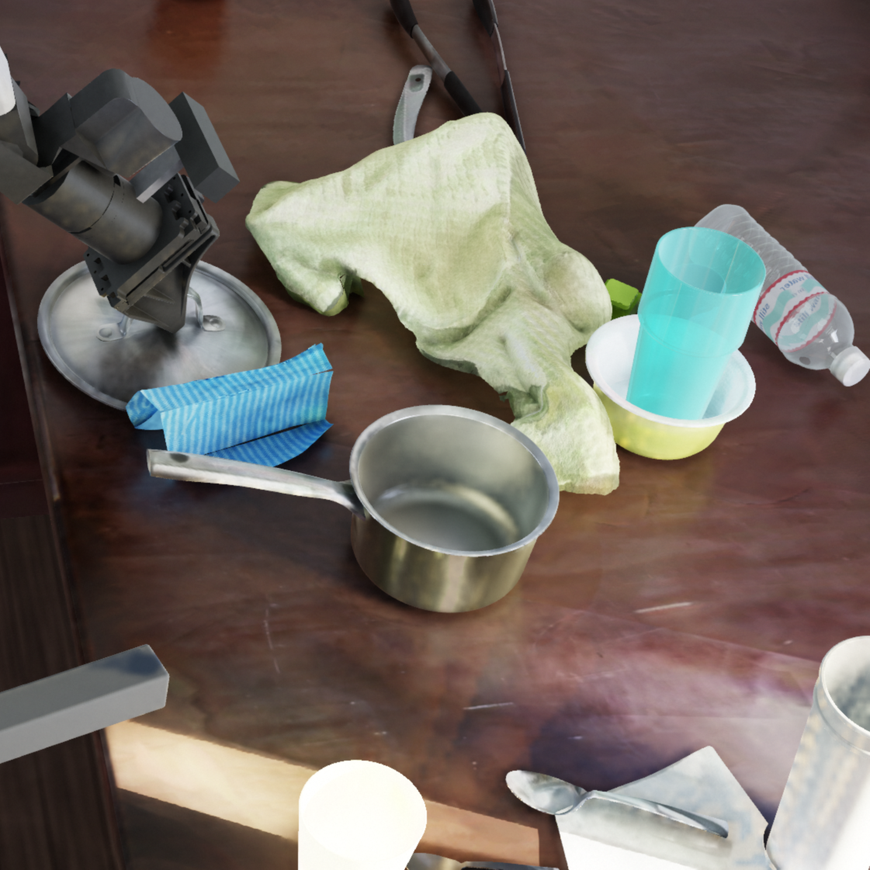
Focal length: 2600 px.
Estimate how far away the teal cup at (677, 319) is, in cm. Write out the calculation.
Real span ~ 8.4 cm
Opposite edges: (638, 306), (743, 341)
Apparent span = sqrt((743 - 638)**2 + (341 - 306)**2) = 111 px
Distance = focal length * real span / apparent span = 2600 * 8.4 / 111 = 196.8 cm
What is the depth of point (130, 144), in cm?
186.9
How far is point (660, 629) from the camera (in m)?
1.920
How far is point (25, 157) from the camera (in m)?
1.851
